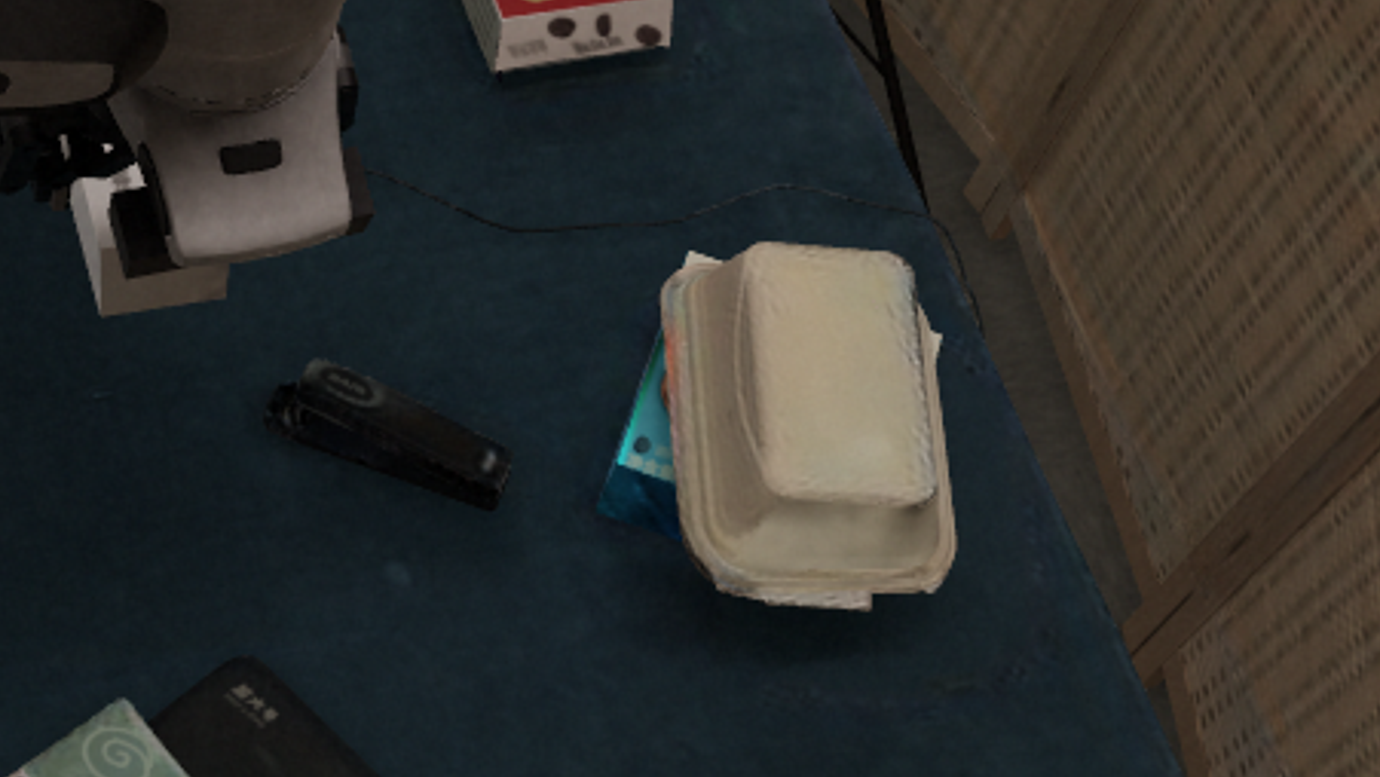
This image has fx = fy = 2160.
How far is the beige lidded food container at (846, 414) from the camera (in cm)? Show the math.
Actual size: about 17.9 cm
Edges: (786, 244), (826, 608)
Size in the image = sqrt((826 - 786)^2 + (608 - 244)^2) = 366 px
Distance from the camera = focal length * actual size / size in the image = 2160 * 17.9 / 366 = 105.6 cm
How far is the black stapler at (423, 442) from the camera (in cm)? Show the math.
Actual size: about 13.0 cm
Edges: (275, 388), (510, 474)
Size in the image = sqrt((510 - 275)^2 + (474 - 388)^2) = 250 px
Distance from the camera = focal length * actual size / size in the image = 2160 * 13.0 / 250 = 112.3 cm
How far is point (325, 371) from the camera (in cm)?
106.3
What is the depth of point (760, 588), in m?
1.022
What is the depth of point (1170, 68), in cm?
182.9
